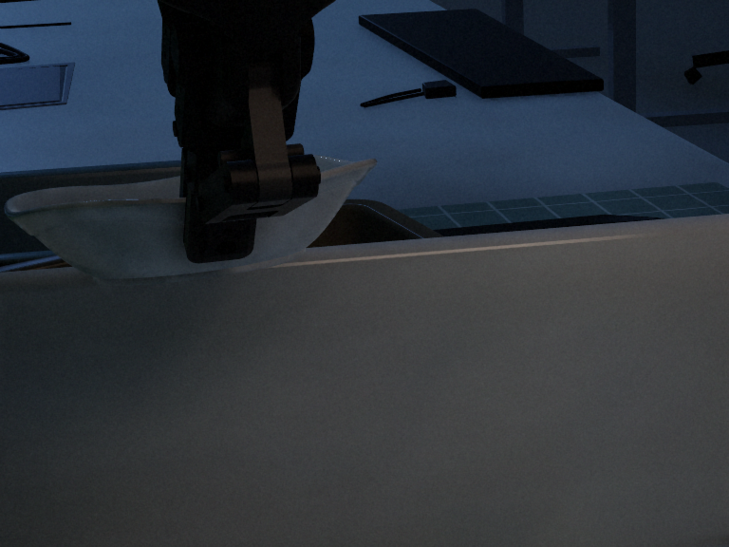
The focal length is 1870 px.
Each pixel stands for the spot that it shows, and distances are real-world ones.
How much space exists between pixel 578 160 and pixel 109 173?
55.0 centimetres

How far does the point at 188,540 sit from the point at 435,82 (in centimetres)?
128.3

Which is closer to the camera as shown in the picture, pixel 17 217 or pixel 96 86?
pixel 17 217

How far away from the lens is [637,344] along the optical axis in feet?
2.621

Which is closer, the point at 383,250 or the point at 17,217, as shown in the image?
the point at 17,217

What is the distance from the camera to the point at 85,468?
29.90 inches

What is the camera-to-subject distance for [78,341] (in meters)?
0.751

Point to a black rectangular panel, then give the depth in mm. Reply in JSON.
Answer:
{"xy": [444, 38], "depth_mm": 2303}

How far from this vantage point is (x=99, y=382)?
755mm

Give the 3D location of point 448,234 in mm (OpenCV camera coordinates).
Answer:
(58, -27, 1285)

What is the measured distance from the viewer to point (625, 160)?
1643mm

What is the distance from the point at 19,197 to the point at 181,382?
0.402 ft

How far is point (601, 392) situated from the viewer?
79.9cm

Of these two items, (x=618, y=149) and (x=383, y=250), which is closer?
(x=383, y=250)

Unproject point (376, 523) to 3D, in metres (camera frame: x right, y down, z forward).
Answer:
(0.005, 0.105, 0.788)

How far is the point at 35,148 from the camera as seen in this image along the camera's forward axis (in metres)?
1.796

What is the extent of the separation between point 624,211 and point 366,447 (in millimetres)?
718

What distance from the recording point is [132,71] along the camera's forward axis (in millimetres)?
2231
